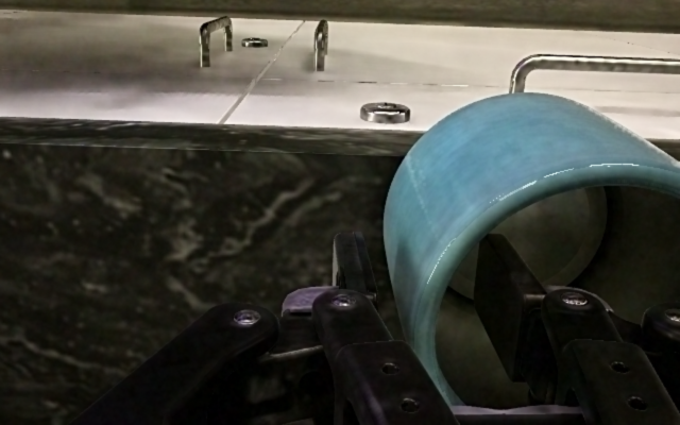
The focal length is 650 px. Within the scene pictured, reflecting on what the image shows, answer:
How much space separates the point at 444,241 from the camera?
140 millimetres

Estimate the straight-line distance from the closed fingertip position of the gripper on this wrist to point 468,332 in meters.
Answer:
0.05

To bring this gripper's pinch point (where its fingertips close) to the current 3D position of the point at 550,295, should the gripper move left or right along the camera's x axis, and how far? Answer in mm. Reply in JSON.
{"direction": "right", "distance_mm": 21}

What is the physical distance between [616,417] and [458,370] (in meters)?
0.09

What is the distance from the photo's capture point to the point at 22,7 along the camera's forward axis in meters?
1.05

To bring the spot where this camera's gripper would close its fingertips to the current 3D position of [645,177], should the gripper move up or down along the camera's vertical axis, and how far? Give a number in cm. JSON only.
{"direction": "up", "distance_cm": 2.1}

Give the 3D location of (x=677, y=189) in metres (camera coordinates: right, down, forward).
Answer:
(0.069, -0.005, 0.133)

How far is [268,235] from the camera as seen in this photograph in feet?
0.75

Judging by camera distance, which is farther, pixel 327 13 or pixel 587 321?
pixel 327 13

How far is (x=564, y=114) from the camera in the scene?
168mm

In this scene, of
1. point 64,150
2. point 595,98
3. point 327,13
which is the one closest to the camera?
point 64,150

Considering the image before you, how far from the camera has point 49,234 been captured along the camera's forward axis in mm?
229

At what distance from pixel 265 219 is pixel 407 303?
8.7 cm

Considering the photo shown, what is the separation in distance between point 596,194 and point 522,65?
0.466ft

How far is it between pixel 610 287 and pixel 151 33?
59.1 centimetres

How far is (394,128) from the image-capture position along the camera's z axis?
29.3 cm

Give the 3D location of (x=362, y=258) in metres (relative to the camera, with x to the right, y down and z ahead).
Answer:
(0.005, 0.011, 0.150)

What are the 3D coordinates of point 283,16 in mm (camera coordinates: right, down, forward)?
(-92, -317, 1053)

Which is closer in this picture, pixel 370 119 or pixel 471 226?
pixel 471 226

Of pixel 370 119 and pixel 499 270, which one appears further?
pixel 370 119

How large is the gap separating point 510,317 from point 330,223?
3.74 inches

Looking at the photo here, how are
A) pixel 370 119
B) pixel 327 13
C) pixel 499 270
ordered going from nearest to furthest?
1. pixel 499 270
2. pixel 370 119
3. pixel 327 13

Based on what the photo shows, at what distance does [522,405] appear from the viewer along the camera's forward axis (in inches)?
7.02

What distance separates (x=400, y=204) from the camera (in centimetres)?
18.5

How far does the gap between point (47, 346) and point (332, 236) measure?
11.6 cm

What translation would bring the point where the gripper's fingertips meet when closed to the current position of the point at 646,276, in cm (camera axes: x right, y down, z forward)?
(7.0, 0.5, 1.9)

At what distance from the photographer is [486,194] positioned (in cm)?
14.0
